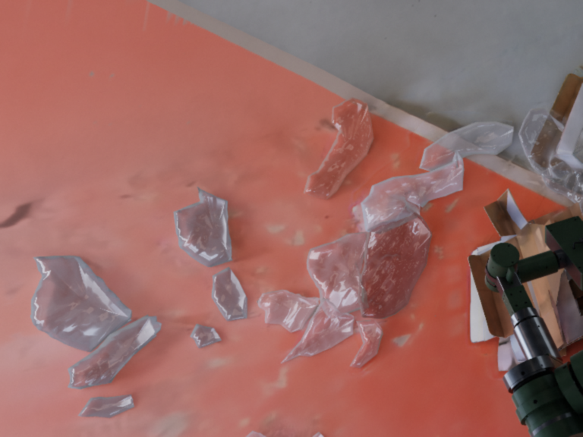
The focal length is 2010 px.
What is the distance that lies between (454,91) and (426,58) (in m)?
0.139

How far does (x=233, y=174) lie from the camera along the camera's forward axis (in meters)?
4.681

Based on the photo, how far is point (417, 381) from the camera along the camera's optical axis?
4.069m

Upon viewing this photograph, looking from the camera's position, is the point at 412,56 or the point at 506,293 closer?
the point at 506,293

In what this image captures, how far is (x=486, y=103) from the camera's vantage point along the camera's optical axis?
434.5 cm

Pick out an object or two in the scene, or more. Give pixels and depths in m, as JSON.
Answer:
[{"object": "clear plastic scrap", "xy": [94, 315], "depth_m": 4.634}, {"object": "clear plastic wrap", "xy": [325, 186], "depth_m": 4.460}]

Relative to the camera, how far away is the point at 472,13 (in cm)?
450.7

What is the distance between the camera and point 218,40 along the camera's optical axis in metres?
4.952

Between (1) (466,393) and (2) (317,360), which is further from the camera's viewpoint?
(2) (317,360)

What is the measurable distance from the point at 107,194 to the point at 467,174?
1.030m

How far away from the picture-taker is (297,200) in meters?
4.519

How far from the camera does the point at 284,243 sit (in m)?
4.476

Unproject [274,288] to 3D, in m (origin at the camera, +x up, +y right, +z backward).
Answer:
(-0.154, -0.038, -4.423)

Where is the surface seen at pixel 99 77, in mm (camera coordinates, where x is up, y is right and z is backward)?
(360, -490, -5140)

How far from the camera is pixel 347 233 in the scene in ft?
14.382

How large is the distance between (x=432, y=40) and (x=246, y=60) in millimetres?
534

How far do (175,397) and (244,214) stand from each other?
0.462 m

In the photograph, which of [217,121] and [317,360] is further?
[217,121]
